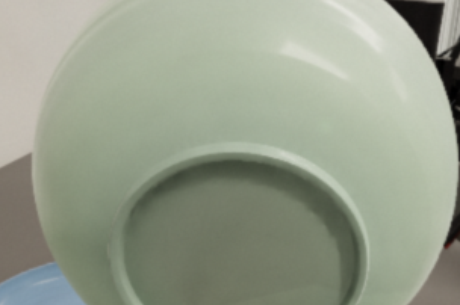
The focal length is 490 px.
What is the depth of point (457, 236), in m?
0.241
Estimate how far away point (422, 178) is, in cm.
11.8
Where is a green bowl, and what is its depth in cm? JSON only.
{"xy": [264, 163], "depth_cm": 10.5}
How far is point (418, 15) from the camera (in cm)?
28.1
